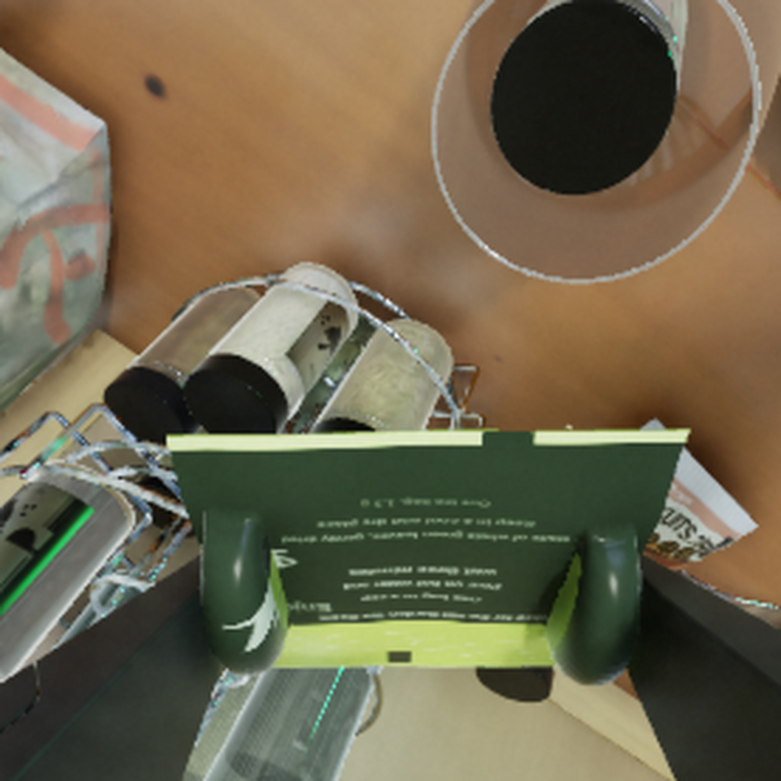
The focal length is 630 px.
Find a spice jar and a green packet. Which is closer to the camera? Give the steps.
Spice jar: at (272, 339), depth ≈ 25.9 cm
Green packet: at (511, 554), depth ≈ 9.5 cm
Comparison: 9.5 < 25.9
Answer: green packet
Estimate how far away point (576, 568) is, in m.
0.09
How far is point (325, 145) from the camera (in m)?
0.28
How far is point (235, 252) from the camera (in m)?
0.33
